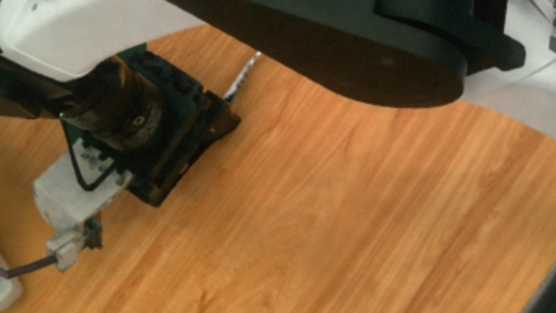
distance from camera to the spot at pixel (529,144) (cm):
64.8
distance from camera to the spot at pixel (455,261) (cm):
63.2
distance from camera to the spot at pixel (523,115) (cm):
39.6
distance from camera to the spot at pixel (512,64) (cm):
33.3
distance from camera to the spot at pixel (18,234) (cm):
73.9
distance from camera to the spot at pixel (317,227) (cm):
66.9
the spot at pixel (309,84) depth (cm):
71.4
